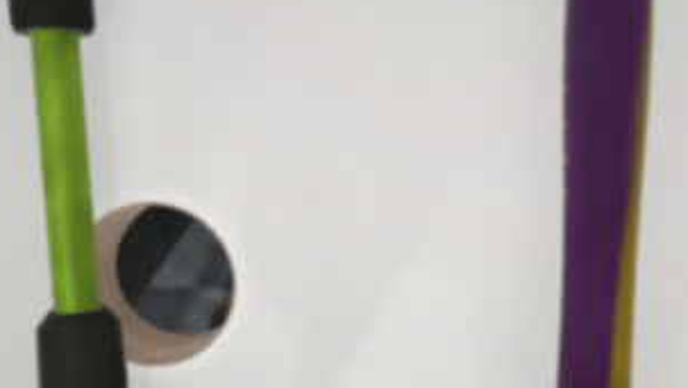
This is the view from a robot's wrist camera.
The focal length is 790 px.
Prompt: Depth reading at pixel (x=94, y=284), in cm? Round it.
Response: About 11 cm

Prompt: What's the distance from my viewpoint to pixel (x=12, y=14), in cm? Round it.
Response: About 10 cm

Prompt: Pixel (x=85, y=157) is how far from the camera, in cm? Round it.
Response: About 11 cm

Prompt: Pixel (x=634, y=148) — depth, in cm? Round it.
Response: About 10 cm

Prompt: Could you estimate how far pixel (x=575, y=116) is from the camera, in cm? Round it.
Response: About 10 cm

Prompt: How far is pixel (x=55, y=271) from me, looking through this camera, in cm? Round it.
Response: About 11 cm

Prompt: How much distance lies between pixel (x=12, y=14) and pixel (x=85, y=157), point to point, in cm? Round it.
Response: About 2 cm

